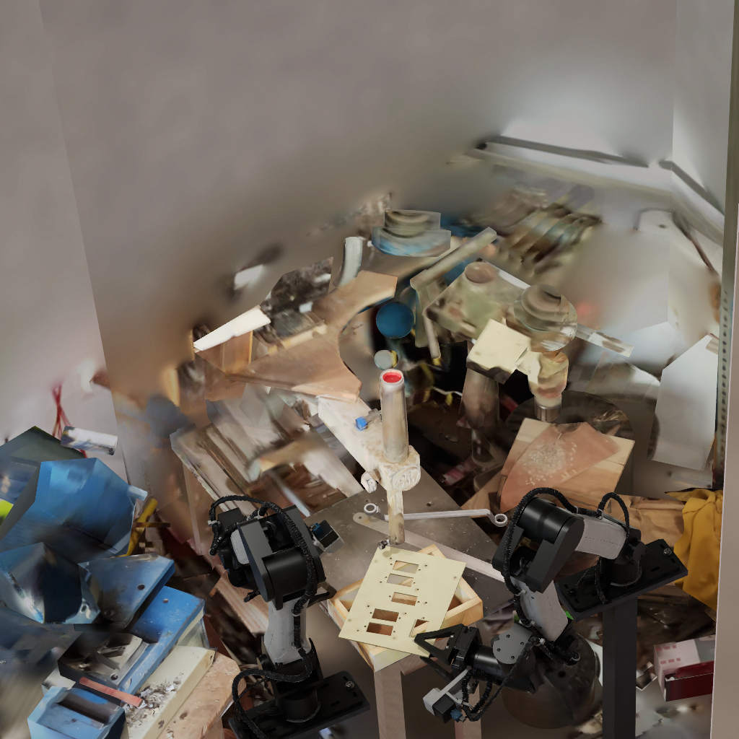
Taking depth into account, what's the distance between the blue machine near column 42, row 540 and the terracotta sheet near column 566, row 446? Tell me briefly.
It comes to 1.06 m.
What's the length of the vector from the wooden board near column 589, row 480 to the cream panel near column 439, row 579? Tell me briefly.
Best guess: 0.47 m.
Estimate the distance that separates pixel column 582, row 525 and the ring spanner near column 503, row 516. Tell me briefly.
Roughly 0.50 m in a straight line.
In this picture, how far from the camera is pixel column 322, row 531? Tell me briefly.
It's about 4.03 m away.
So how far away from us is the wooden board near column 589, row 480 in this picture? Tell me briefly.
Around 4.48 m.
Say which is nearer to the lens: the blue machine near column 42, row 540 or the terracotta sheet near column 566, row 446. Tell me briefly.
The blue machine is the nearer one.
What's the straight distance from pixel column 322, row 531 over to pixel column 442, row 592? Tell me briefly.
Close to 0.23 m.
I want to know how far the cream panel near column 439, row 579 is from the camera. Tell me briefly.
Close to 4.13 m.
